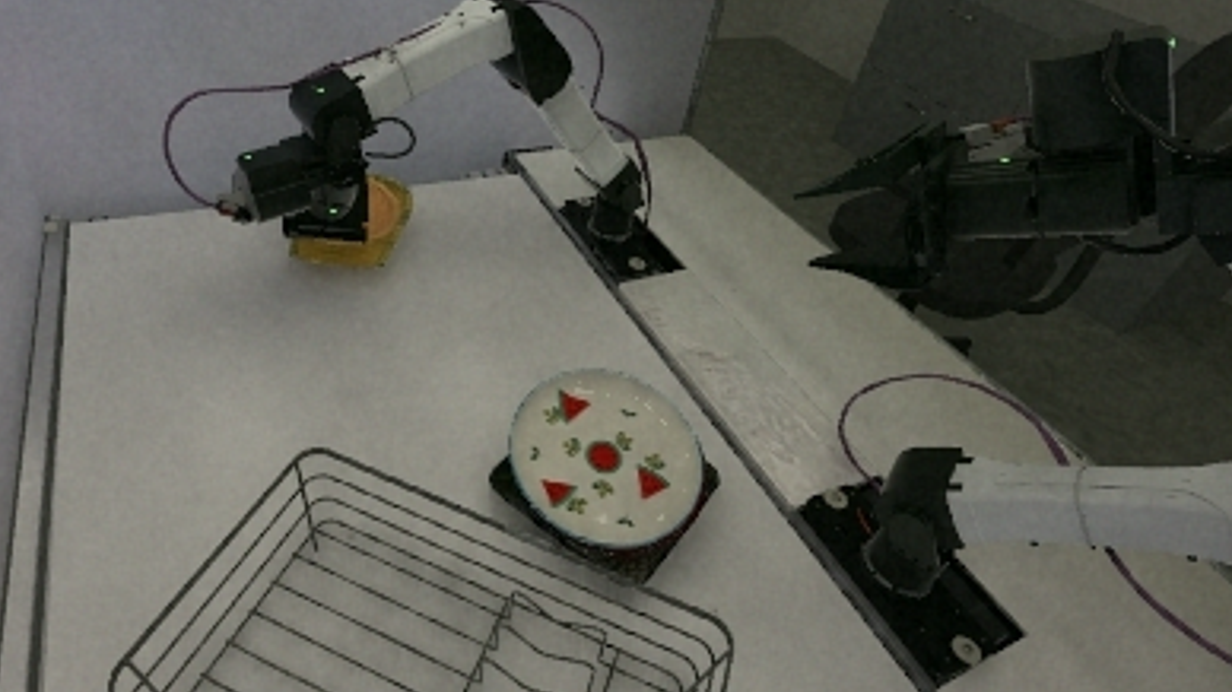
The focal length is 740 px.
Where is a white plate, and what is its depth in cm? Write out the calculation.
Position in the image: (627, 465)
Edges: (535, 387), (676, 528)
Size in pixels = sqrt((676 - 535)^2 + (528 - 387)^2) = 199 px
Actual size ≈ 20.2 cm
Depth = focal length * actual size / size in pixels = 740 * 20.2 / 199 = 75.1 cm
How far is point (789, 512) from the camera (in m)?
0.814
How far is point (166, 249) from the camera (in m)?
1.044
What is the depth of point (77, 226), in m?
1.060
